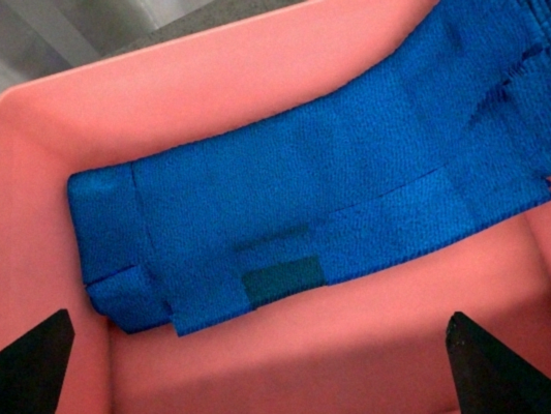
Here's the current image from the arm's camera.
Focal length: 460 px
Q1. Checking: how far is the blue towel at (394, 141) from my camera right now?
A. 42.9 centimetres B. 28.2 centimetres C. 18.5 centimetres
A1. B

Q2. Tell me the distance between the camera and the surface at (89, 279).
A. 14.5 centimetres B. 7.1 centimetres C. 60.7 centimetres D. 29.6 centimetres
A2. D

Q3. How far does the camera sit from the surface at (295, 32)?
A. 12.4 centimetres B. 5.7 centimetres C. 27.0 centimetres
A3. C

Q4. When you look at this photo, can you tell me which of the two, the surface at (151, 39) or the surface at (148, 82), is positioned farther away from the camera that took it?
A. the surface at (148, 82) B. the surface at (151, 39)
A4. B

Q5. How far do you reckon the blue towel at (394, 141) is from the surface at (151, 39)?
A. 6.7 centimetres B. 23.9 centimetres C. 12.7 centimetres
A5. B

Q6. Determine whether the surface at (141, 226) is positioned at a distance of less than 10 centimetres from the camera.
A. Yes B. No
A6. B

